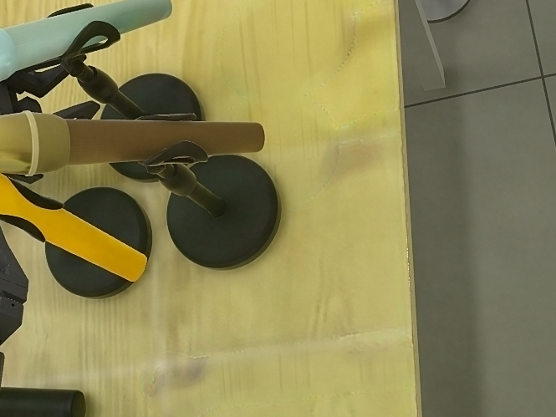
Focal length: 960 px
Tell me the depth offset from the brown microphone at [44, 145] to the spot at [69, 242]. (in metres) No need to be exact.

0.1 m

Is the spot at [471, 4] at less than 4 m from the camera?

Yes

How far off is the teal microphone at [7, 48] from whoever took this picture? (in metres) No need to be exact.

0.7 m

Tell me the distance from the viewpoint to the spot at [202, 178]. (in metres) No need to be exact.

0.9 m

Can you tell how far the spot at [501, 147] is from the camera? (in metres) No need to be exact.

1.6 m

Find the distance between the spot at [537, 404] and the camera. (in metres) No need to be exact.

1.5 m

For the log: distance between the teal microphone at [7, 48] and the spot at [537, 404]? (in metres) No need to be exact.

1.1 m

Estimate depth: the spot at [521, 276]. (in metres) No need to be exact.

1.5 m

